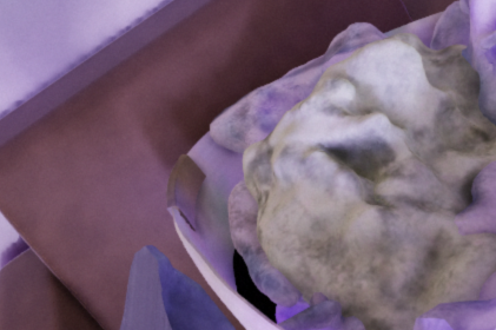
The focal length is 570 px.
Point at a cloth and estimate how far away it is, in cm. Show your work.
Pixel: (384, 160)
Opposite edges: (311, 94), (486, 281)
Span in pixels = sqrt((486 - 311)**2 + (281 - 94)**2) = 256 px
True span ~ 19.2 cm
Depth = focal length * true span / span in pixels = 570 * 19.2 / 256 = 42.8 cm
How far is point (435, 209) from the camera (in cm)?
40.8
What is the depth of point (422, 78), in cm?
44.4
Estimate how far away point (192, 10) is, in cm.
69.4
